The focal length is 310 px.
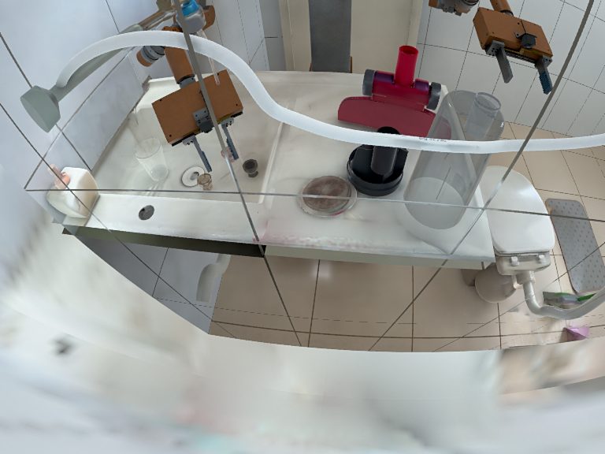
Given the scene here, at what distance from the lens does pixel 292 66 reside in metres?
1.956

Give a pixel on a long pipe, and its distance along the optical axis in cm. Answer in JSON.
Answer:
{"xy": [543, 309], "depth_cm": 89.1}

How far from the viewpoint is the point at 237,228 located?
50.6 cm

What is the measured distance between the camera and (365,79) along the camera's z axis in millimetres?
516

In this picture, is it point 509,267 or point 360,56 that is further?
point 360,56

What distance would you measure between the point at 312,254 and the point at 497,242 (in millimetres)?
925

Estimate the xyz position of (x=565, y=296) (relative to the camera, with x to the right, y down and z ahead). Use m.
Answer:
(1.418, 0.376, 1.227)

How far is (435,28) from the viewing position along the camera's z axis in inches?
61.96

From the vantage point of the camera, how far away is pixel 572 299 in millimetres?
1210

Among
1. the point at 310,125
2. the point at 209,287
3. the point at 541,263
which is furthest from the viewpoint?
the point at 541,263

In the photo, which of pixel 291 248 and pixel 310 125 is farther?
pixel 291 248

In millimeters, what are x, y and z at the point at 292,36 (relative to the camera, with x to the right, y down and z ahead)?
(-64, -1238, 1763)

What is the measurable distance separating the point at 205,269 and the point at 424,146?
2.331ft

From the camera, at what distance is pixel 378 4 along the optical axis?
1493 mm

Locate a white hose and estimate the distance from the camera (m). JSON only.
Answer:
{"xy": [427, 144], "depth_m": 0.313}

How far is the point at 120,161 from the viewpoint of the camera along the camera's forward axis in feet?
2.335

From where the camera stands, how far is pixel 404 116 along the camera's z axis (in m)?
0.567

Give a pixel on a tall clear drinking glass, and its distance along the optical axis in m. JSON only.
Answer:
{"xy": [148, 153], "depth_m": 0.697}

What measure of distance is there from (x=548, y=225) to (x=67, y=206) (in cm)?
164.8

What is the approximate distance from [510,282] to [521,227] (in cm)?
25.2
